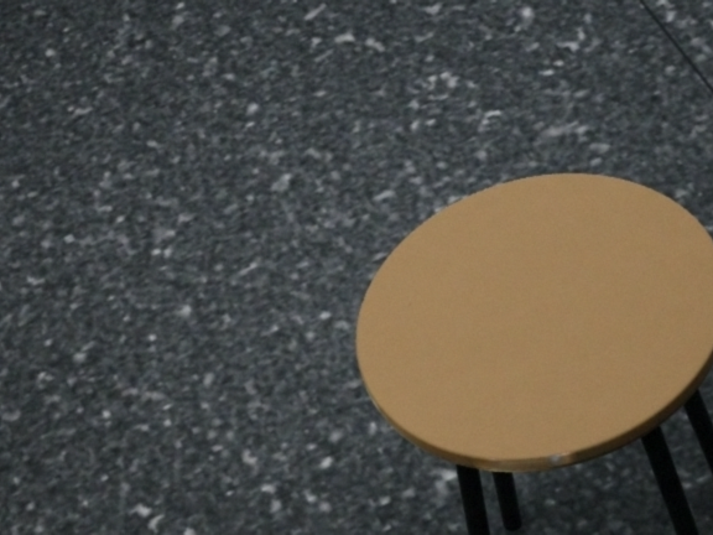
Operator: distance from pixel (438, 474) to pixel (529, 476) (meters)? Round it.
Robot: Around 0.1 m.
Operator: Checking: how far is pixel (38, 287) from my camera right now (meters)? Round it.
Robot: Around 3.2 m.
Operator: Along the viewing direction, how far away is the stool near (589, 326) (meters)? Round it.
Robot: Around 2.4 m.
Operator: I wonder if pixel (485, 15) is further away from the camera than pixel (548, 250). Return a boolean.
Robot: True
Operator: i need the depth for pixel (438, 474)
Measure in meters. Round it.
Robot: Around 2.9 m.
Operator: I want to know how far pixel (529, 476) is from the camera. Measure in meters. Round it.
Robot: Around 2.9 m.
Operator: Camera-to-pixel (430, 305) range (meters)? Round it.
Robot: Around 2.4 m.
Operator: Between pixel (485, 15) and the stool near (589, 326), what's the distance (meters)? Round it.
Robot: Around 1.0 m.
